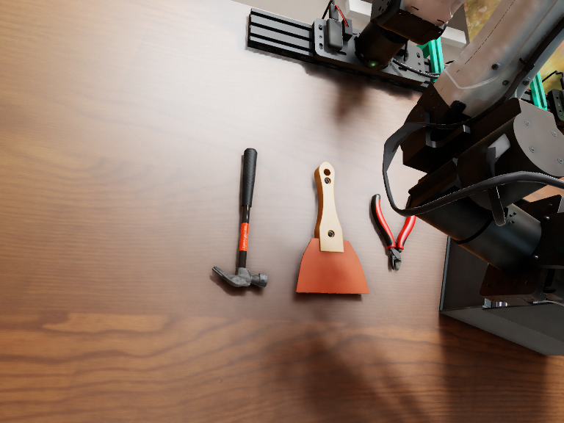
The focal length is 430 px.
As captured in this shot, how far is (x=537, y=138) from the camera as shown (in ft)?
1.011

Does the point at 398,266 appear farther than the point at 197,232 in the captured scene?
Yes

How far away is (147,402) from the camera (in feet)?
1.458

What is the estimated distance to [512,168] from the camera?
305 millimetres

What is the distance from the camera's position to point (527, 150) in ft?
0.975

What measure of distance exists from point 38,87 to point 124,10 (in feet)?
0.533

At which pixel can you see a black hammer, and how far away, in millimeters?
[250,175], 552 millimeters

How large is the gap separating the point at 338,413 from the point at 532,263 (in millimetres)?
285

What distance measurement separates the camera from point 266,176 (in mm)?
577

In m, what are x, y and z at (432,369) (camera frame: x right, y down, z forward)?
(0.201, 0.212, 0.574)

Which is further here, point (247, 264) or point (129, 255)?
point (247, 264)

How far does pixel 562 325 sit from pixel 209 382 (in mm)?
412

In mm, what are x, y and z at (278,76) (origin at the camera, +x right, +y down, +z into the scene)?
(-5, -202, 637)

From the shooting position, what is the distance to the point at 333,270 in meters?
0.553

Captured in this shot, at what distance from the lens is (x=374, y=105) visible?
68.6 cm

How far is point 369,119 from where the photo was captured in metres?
0.673

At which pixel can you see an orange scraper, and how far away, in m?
(327,270), 0.550 m

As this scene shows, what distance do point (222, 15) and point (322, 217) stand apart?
33.7 centimetres

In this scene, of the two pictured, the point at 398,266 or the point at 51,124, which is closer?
the point at 51,124
